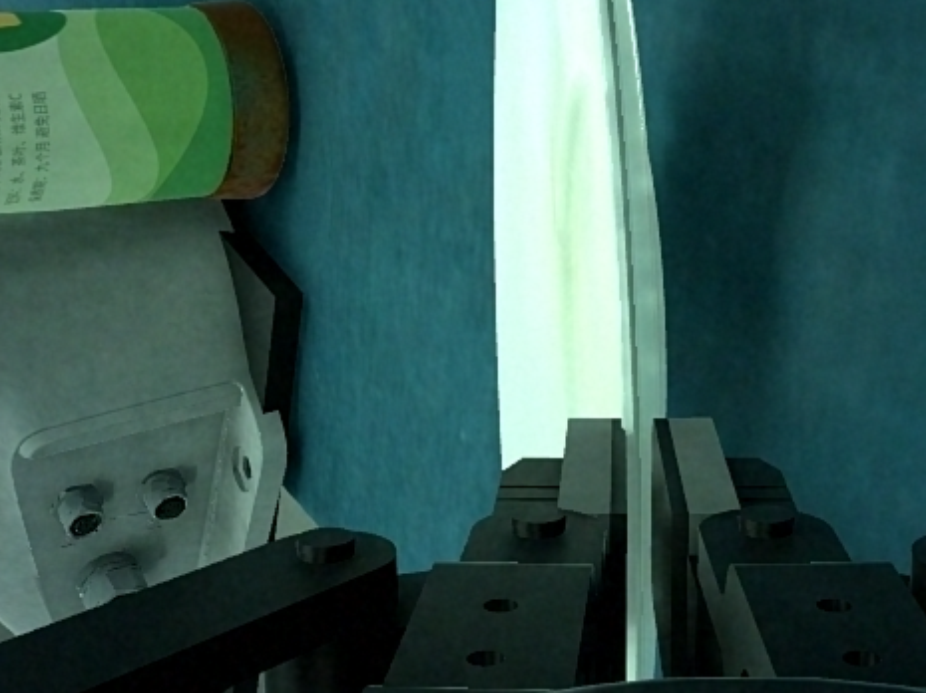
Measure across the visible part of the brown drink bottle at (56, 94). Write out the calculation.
Physical size ≈ 6.3 cm
Edges: (53, 10), (60, 208)
Apparent size = sqrt((60 - 53)^2 + (208 - 10)^2) = 198 px
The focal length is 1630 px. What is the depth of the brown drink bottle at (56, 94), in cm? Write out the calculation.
Depth = focal length * physical size / apparent size = 1630 * 6.3 / 198 = 51.9 cm
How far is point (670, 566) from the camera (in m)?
0.156
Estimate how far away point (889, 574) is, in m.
0.121
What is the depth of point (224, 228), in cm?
58.3
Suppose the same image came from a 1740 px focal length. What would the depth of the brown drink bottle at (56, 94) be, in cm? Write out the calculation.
Depth = focal length * physical size / apparent size = 1740 * 6.3 / 198 = 55.4 cm
